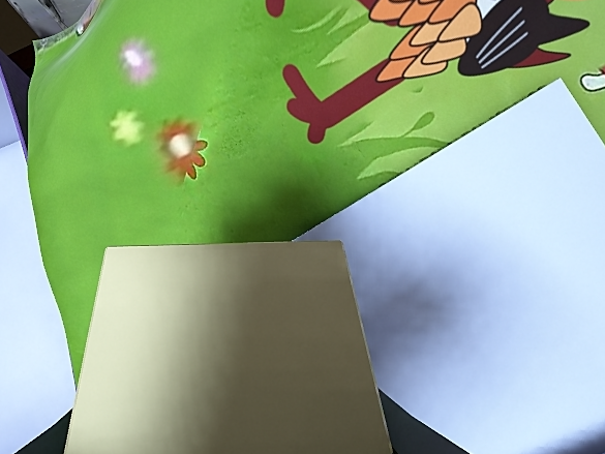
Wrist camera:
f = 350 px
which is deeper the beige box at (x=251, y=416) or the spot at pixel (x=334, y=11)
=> The spot at pixel (x=334, y=11).
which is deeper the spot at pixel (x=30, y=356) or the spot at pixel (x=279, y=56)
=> The spot at pixel (x=30, y=356).
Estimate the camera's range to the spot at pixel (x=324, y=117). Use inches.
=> About 8.4 in.
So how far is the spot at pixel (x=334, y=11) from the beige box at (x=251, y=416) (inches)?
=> About 7.9 in.
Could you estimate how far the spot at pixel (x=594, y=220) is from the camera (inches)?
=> About 8.0 in.
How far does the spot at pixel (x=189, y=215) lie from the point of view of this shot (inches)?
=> About 7.7 in.
